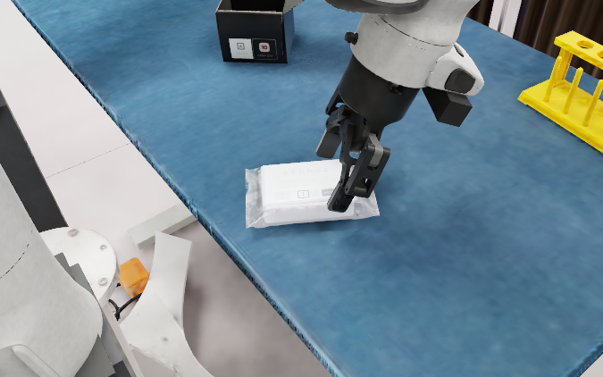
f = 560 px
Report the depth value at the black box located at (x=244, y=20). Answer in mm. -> approximately 832 mm
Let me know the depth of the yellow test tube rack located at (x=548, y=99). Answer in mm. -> approximately 756 mm
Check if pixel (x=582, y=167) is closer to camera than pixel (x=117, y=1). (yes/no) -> yes
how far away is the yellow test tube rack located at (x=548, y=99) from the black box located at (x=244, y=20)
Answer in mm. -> approximately 449 mm
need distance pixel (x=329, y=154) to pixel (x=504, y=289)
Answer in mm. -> approximately 249 mm
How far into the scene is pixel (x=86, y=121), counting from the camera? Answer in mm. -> approximately 1994 mm
